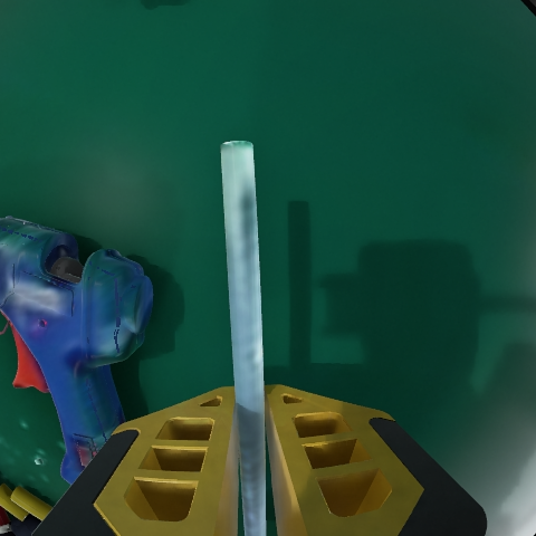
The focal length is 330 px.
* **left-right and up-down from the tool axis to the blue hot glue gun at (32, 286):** 7.0 centimetres to the left and 2.9 centimetres up
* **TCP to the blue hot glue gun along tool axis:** 1.5 centimetres
